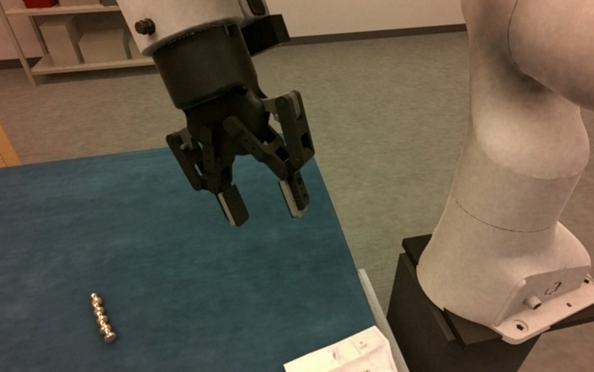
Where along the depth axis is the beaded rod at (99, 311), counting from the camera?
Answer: 475 mm
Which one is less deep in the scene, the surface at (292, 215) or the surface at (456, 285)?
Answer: the surface at (292, 215)
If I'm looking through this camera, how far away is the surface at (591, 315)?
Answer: 452 mm
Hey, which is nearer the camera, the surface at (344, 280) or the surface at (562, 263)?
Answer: the surface at (562, 263)
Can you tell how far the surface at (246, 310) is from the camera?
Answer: 482 mm
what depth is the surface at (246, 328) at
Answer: 462 mm
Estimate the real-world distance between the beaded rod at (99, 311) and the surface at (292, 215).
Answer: 308 mm
